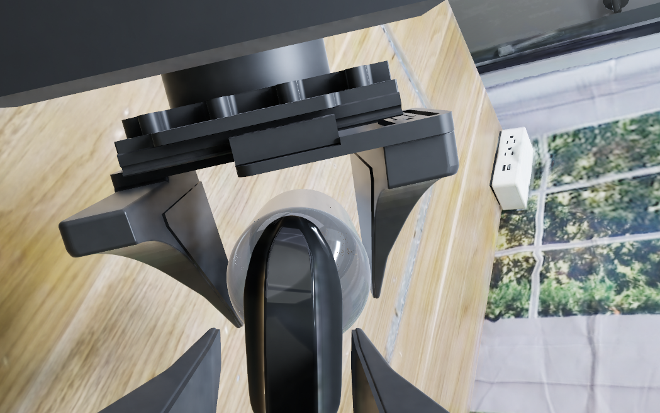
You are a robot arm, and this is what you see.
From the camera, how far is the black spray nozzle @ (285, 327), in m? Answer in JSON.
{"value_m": 0.147}
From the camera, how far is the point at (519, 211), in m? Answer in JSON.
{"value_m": 0.994}
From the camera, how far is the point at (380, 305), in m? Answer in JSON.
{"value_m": 0.612}
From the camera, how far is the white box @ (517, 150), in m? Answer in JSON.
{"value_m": 0.976}
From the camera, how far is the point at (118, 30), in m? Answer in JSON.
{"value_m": 0.089}
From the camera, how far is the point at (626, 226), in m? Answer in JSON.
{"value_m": 0.846}
